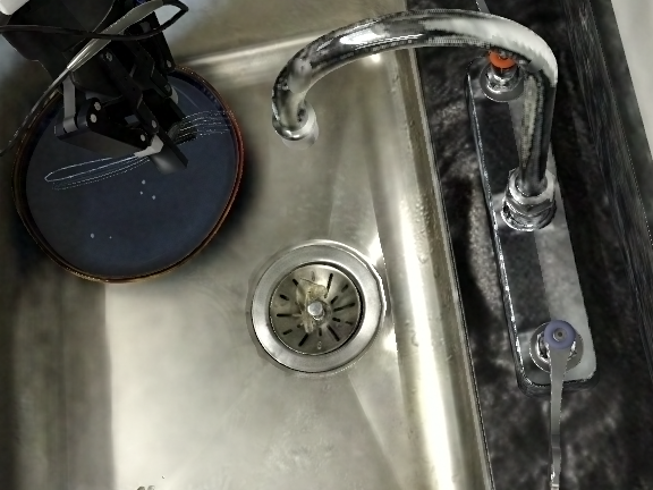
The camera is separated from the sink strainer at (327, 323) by 90.1 cm.
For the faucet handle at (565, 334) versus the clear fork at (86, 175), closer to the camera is the faucet handle.
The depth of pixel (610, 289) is 69.8 cm.
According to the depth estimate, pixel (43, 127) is 94.8 cm from the camera.
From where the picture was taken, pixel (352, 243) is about 89.8 cm away.
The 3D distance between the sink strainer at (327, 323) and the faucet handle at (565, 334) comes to 31.3 cm.
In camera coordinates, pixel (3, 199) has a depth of 92.7 cm.
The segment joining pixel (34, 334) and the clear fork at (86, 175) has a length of 21.9 cm.
